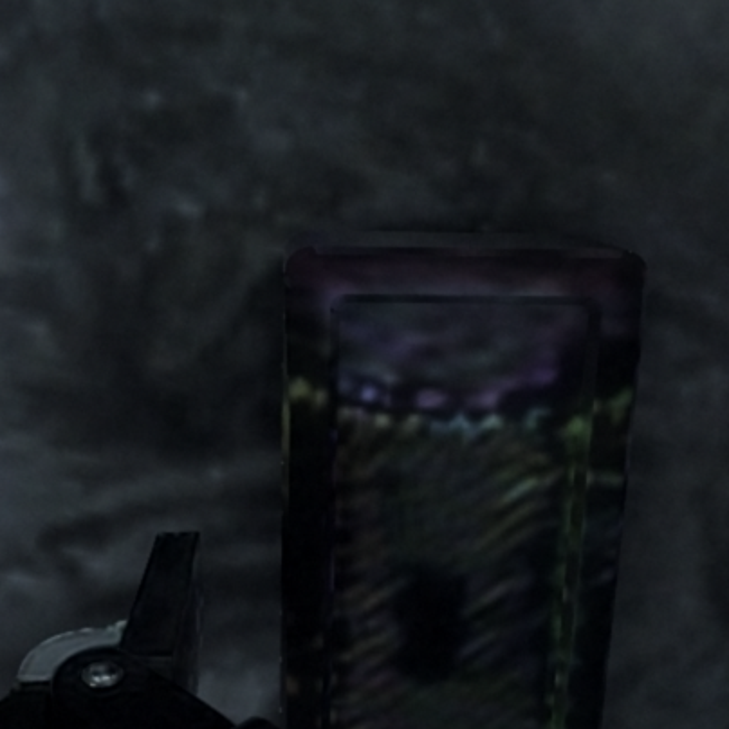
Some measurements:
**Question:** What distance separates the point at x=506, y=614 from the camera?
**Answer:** 15.4cm

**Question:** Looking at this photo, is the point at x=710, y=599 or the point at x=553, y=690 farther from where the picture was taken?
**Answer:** the point at x=710, y=599

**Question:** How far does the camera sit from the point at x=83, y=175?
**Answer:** 15.9cm

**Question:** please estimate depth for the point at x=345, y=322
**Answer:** 14.1cm

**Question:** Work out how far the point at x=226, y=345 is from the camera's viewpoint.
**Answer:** 16.7cm

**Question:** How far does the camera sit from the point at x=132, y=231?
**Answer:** 16.2cm

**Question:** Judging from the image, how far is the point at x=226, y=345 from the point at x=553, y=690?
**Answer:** 7.9cm

